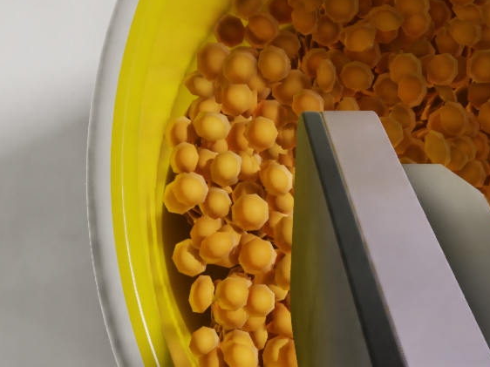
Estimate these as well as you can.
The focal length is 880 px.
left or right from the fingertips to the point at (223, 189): right
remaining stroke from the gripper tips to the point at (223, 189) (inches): 0.9
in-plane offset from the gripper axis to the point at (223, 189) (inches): 0.5 right / 0.5 down
